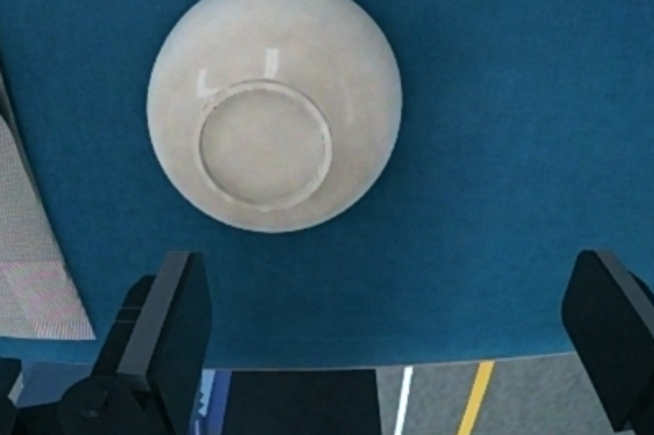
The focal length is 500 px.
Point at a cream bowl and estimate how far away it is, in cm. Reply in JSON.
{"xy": [306, 89], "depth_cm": 16.8}
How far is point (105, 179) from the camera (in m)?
0.247
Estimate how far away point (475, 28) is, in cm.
20.7
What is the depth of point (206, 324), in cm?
10.7
